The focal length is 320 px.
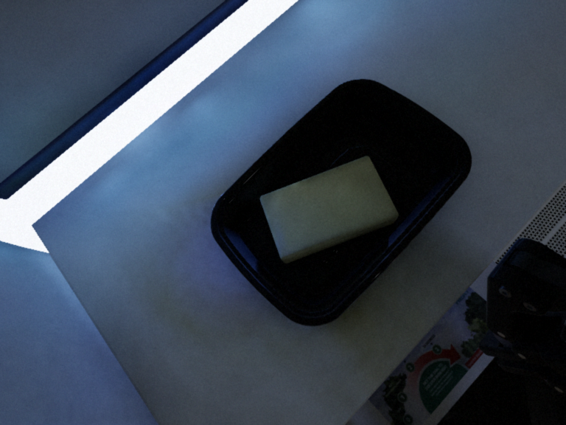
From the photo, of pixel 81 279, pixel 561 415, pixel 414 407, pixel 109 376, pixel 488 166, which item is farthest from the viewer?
pixel 561 415

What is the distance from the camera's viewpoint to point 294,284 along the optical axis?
301mm

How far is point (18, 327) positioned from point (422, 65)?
0.454 metres

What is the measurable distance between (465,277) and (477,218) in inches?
2.28

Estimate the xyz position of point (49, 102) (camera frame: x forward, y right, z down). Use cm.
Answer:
(30.5, -22.5, -10.6)

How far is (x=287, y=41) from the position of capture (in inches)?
15.68

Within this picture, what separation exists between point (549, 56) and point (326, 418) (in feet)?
1.406

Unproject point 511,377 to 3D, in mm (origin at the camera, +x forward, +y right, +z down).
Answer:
(911, 656, 472)

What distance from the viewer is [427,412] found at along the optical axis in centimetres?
39.7

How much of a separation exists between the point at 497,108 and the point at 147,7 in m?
0.368

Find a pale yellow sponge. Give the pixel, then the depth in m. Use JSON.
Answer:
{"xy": [330, 214], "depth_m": 0.292}

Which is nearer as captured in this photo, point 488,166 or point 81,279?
point 488,166

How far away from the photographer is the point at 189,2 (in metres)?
0.336

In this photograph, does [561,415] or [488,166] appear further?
[561,415]

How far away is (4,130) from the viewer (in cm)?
29.5

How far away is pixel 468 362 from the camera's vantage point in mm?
408

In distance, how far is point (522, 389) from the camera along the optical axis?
84.2 centimetres

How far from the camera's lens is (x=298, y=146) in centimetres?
31.9
